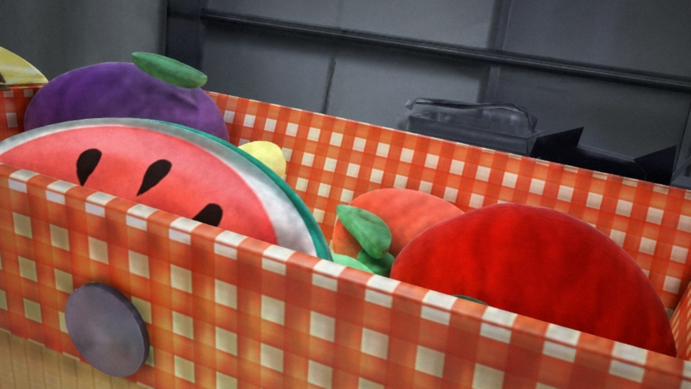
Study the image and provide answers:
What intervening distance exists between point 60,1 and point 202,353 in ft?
4.39

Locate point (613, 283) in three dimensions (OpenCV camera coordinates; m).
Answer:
(0.068, 0.023, 0.198)

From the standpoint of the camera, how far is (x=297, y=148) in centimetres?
33.1

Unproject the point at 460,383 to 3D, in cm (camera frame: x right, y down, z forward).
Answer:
(2.0, 3.3, 13.4)

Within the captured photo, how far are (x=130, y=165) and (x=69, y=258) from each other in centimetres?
3.6

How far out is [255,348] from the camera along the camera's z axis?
0.499 feet

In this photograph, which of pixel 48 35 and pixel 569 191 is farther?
pixel 48 35

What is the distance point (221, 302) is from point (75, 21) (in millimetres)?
1351

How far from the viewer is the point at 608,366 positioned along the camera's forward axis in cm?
12.1

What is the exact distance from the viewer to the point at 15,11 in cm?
130.4

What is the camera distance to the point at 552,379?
12.6 cm

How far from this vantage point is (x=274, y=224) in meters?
0.18

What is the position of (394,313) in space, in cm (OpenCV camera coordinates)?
(0.9, 2.1, 13.5)

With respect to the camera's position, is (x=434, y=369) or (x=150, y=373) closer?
(x=434, y=369)

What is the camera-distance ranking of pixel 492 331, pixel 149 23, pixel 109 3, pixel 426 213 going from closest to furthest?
pixel 492 331 < pixel 426 213 < pixel 109 3 < pixel 149 23

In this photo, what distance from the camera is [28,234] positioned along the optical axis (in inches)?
6.72

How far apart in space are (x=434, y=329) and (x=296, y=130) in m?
0.21

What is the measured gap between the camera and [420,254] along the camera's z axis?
0.714 ft

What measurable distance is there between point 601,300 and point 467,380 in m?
0.07

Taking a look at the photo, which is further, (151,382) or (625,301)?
(625,301)

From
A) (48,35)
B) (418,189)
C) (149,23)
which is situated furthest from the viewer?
(149,23)

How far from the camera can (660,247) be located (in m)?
0.27

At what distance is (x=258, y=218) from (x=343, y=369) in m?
0.05
